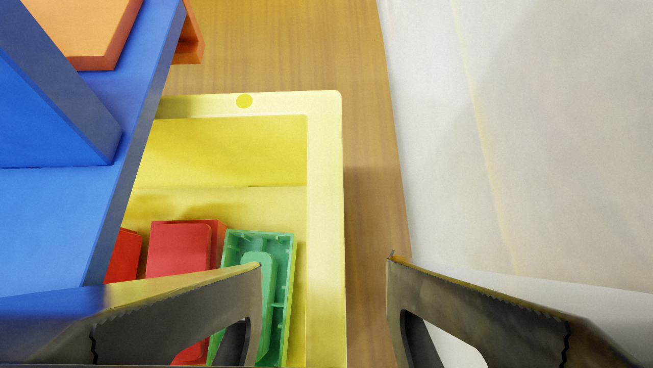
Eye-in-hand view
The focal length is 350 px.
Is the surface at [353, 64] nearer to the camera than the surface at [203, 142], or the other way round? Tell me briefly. Going with the surface at [203, 142].
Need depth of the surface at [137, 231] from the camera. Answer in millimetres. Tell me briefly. The depth is 181 mm.
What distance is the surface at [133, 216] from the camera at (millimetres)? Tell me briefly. 183 mm from the camera.
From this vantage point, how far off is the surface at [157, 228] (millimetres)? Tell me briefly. Maybe 158 mm.
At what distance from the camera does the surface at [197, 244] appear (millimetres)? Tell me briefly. Approximately 156 mm.
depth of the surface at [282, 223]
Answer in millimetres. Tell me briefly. 182 mm, roughly.
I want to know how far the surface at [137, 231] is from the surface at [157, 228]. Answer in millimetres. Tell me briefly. approx 32 mm
